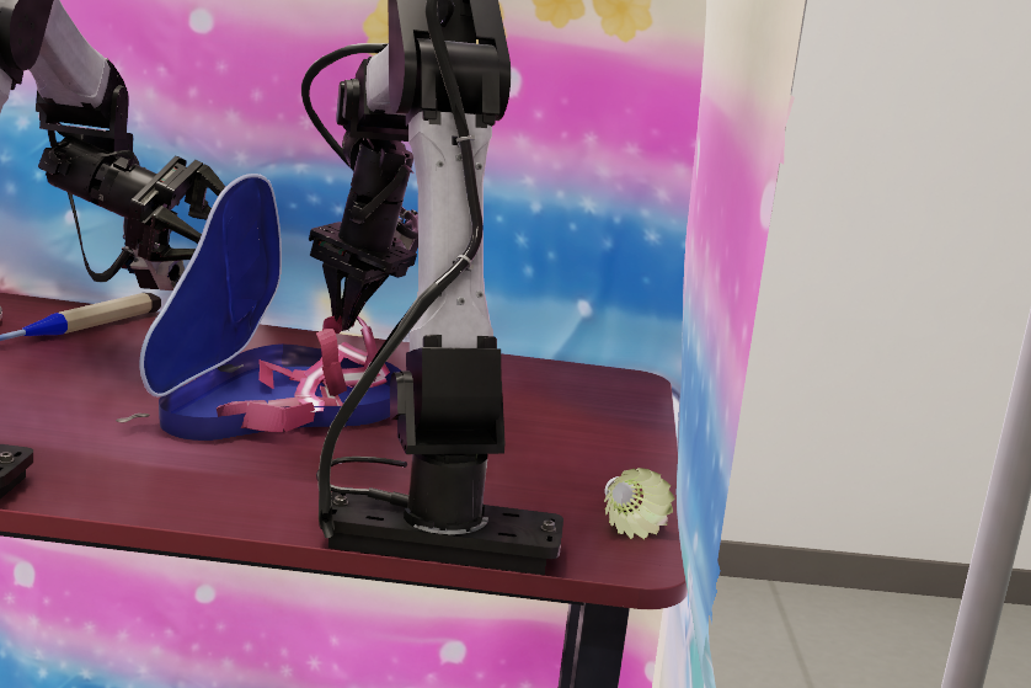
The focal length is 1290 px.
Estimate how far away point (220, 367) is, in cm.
139.6
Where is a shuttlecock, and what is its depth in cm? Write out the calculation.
Location: (655, 517)
Edges: (639, 468), (639, 536)
Size in the image = 536 - 468 = 68 px
Physical size: about 6.1 cm
Distance from the camera = focal length * physical size / size in the image = 1290 * 6.1 / 68 = 115.7 cm
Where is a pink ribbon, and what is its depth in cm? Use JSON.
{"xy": [342, 378], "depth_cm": 138.5}
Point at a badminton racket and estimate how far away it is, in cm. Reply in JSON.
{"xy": [89, 320], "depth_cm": 152.6}
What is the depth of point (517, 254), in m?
1.617
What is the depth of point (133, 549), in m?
1.145
